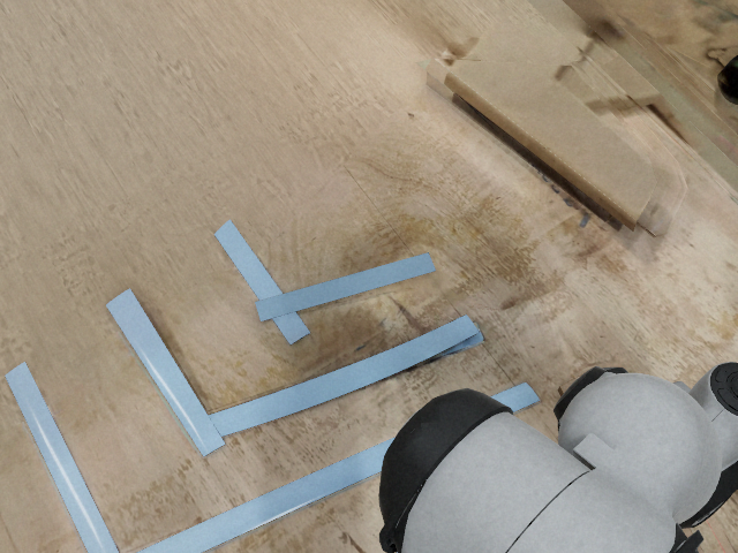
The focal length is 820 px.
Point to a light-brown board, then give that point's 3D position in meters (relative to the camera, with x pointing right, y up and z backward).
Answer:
(529, 101), at (0.268, 0.291, -1.374)

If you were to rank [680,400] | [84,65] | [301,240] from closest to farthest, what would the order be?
1. [680,400]
2. [301,240]
3. [84,65]

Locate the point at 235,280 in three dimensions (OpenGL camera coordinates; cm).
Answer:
(-20.8, -0.6, -129.0)

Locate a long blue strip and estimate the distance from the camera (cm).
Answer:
(294, 500), 112.8 cm

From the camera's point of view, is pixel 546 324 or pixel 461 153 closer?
pixel 546 324

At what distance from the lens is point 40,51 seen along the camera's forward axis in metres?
1.506

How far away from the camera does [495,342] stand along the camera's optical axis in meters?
1.244

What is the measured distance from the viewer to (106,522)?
3.665 feet

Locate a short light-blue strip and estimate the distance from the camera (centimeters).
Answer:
(373, 279), 128.9 centimeters

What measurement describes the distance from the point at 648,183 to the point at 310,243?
1.781 feet

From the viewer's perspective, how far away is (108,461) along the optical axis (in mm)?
1156

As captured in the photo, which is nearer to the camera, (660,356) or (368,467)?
(368,467)

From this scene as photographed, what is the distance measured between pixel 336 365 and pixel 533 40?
0.735 metres

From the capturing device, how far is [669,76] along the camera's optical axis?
1671 millimetres

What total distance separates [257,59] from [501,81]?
1.457 ft

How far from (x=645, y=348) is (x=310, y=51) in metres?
0.786

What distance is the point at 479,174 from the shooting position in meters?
1.387

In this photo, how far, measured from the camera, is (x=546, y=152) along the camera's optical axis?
133.3 cm

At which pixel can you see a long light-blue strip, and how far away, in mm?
(253, 417), 1183 mm

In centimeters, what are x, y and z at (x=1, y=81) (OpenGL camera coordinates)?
(-65.6, 34.9, -147.3)

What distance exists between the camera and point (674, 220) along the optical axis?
1347 millimetres
